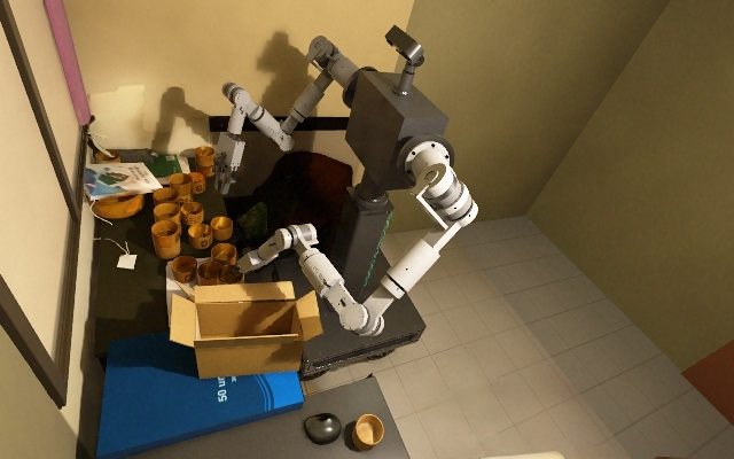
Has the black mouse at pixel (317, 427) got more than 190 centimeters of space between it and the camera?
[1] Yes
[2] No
[2] No
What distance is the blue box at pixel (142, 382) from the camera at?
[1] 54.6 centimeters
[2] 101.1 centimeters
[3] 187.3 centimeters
[2] 101.1 centimeters
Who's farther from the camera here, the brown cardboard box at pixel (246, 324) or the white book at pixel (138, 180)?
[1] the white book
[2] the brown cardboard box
[1] the white book
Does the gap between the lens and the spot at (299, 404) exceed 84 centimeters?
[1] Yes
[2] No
[1] Yes
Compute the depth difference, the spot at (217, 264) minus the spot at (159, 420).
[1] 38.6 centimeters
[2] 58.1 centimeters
[1] 38.6 centimeters
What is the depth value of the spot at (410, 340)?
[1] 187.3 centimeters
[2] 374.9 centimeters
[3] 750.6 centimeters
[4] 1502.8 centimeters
[1] 187.3 centimeters
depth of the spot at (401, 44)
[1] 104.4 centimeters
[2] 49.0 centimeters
[1] 104.4 centimeters
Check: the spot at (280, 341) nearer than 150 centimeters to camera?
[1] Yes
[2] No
[1] Yes
